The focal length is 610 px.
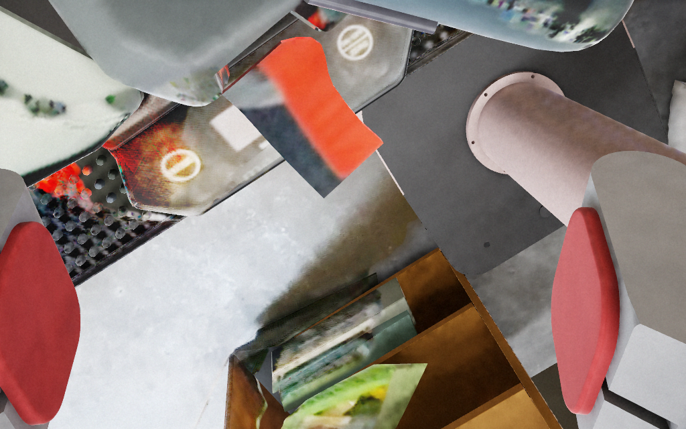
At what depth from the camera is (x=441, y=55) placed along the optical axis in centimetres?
105.6

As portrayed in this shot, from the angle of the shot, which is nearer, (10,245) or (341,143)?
(10,245)

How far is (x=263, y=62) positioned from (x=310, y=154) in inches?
1.28

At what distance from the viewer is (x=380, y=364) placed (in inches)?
46.32

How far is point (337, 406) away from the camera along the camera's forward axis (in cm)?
119.2

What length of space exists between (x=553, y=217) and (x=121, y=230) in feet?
3.375

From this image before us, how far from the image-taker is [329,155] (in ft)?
0.662

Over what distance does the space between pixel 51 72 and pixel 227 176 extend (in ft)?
0.414

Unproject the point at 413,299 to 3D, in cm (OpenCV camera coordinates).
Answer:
(16.9, 20.5, 147.2)

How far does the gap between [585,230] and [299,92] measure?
0.115 meters

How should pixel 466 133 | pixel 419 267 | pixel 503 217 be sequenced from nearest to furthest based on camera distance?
pixel 466 133 → pixel 503 217 → pixel 419 267

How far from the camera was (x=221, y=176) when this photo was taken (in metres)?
0.307

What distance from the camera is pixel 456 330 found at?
3.995 ft

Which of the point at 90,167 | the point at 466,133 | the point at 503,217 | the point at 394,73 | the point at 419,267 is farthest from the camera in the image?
the point at 419,267

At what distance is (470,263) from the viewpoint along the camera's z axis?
48.38 inches

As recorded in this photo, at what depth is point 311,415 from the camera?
121.0 centimetres

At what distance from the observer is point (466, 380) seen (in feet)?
4.168

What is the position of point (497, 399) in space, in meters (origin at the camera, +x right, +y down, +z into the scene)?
(0.250, 0.300, 0.984)

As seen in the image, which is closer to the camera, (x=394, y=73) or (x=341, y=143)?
(x=341, y=143)

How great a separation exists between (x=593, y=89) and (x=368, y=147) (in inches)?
40.83

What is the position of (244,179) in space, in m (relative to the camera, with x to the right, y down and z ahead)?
(-0.050, -0.018, 0.310)
